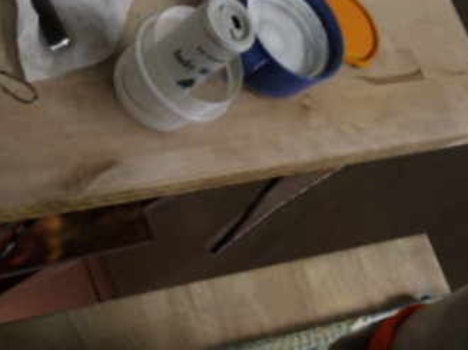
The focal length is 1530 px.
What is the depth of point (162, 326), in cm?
118.3
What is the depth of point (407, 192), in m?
1.838
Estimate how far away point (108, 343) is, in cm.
114.8
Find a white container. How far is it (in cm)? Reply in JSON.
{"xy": [183, 45], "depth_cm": 115.9}
